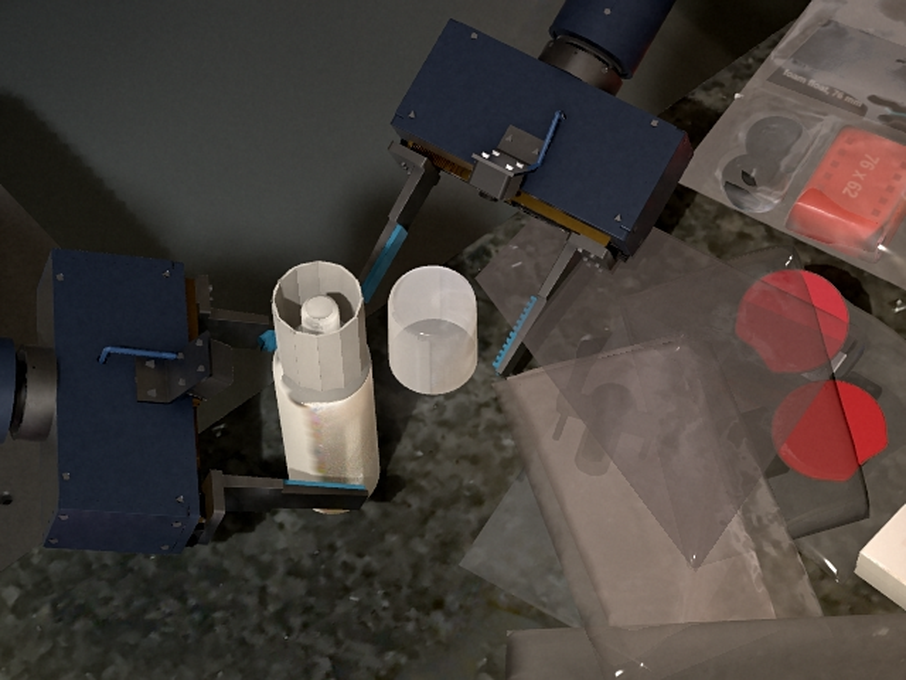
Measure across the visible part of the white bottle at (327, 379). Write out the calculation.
Actual size ≈ 5.2 cm
Opposite edges: (274, 384), (372, 376)
Size in pixels = √((372 - 274)² + (384 - 376)²) = 98 px
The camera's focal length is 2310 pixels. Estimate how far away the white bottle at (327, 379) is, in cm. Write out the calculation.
Distance from the camera = focal length · actual size / size in pixels = 2310 · 5.2 / 98 = 122.6 cm
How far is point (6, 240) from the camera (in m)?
1.908
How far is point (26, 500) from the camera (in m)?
1.779
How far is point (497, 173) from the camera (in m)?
1.307
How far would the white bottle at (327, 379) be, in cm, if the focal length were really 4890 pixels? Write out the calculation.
Distance from the camera = focal length · actual size / size in pixels = 4890 · 5.2 / 98 = 259.5 cm
